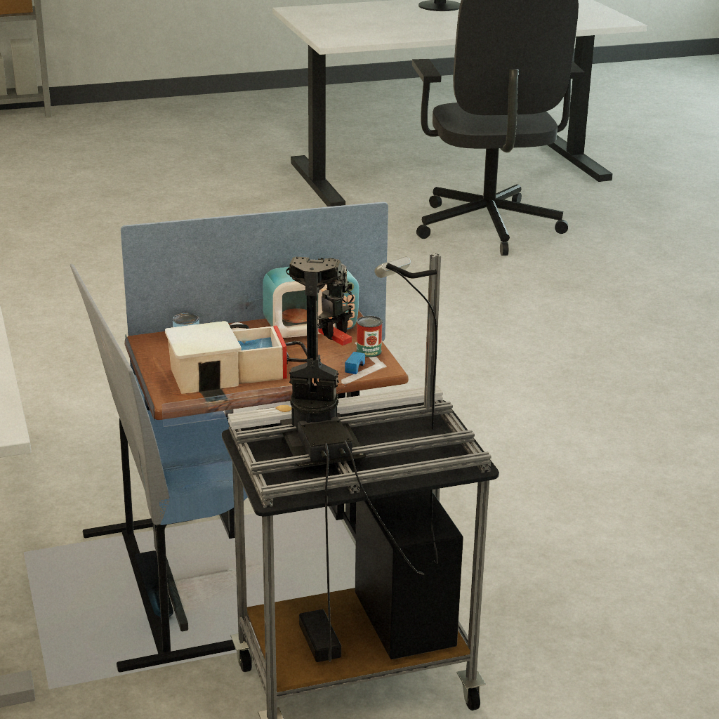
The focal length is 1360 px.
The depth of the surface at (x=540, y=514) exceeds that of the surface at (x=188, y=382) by 2.6 ft.
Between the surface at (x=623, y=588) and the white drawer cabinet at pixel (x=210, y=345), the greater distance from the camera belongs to the surface at (x=623, y=588).
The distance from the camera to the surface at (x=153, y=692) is 10.4 ft.
